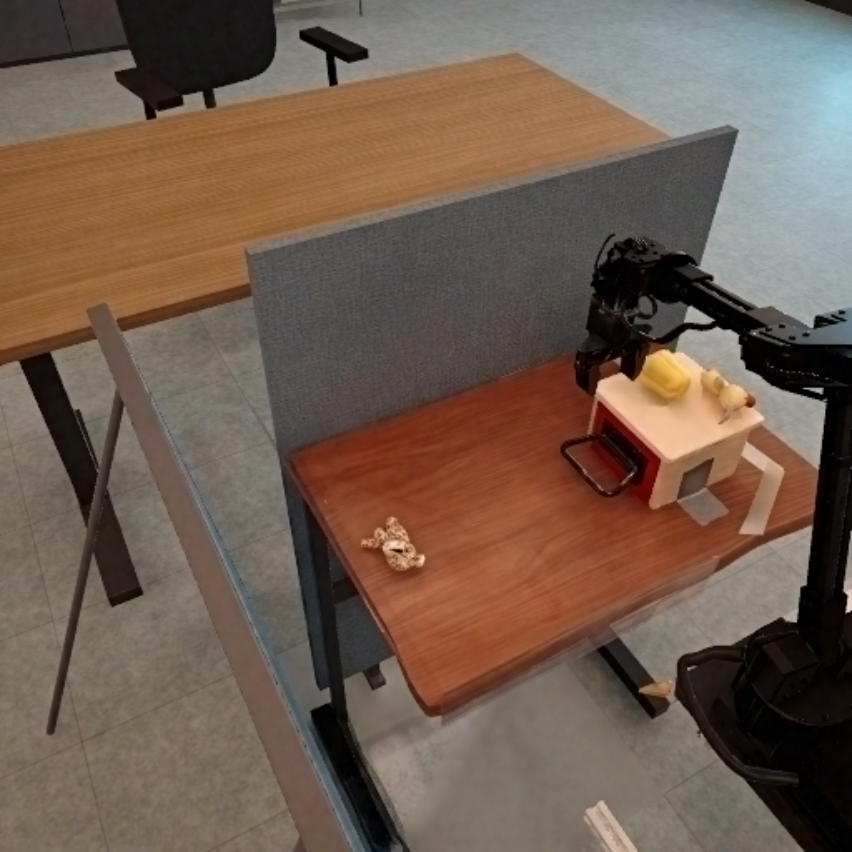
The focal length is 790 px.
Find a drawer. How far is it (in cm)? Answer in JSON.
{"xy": [643, 466], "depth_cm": 95.6}
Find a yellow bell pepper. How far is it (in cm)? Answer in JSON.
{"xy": [651, 376], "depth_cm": 96.2}
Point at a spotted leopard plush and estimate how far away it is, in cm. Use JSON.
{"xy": [395, 536], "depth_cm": 90.6}
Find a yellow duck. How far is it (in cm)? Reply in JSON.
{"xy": [741, 398], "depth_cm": 93.5}
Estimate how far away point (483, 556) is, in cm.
92.0
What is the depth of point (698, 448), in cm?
91.0
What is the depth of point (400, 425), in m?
1.08
